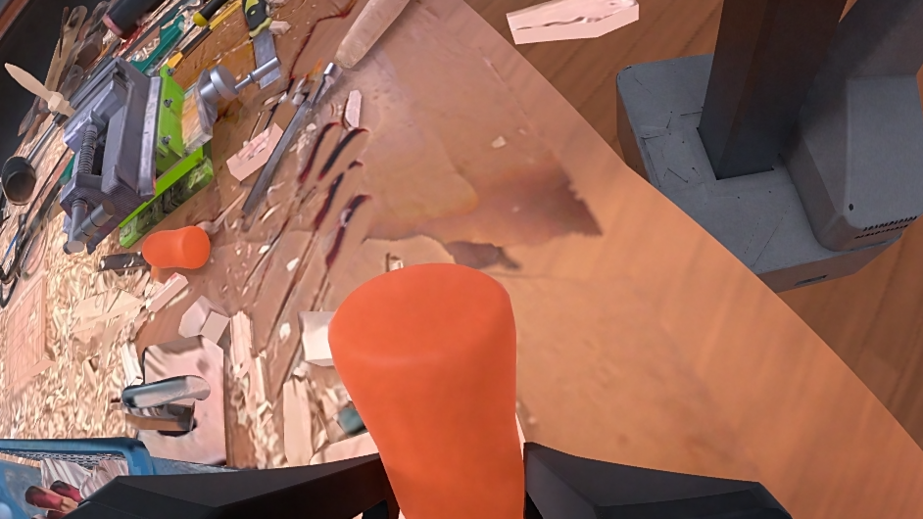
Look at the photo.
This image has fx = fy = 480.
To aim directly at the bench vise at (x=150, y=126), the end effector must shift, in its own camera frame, up.
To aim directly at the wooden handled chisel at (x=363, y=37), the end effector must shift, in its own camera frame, up.
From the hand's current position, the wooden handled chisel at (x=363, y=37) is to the left.
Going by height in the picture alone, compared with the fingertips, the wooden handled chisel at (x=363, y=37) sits higher.
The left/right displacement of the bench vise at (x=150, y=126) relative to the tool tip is 0.282 metres left.
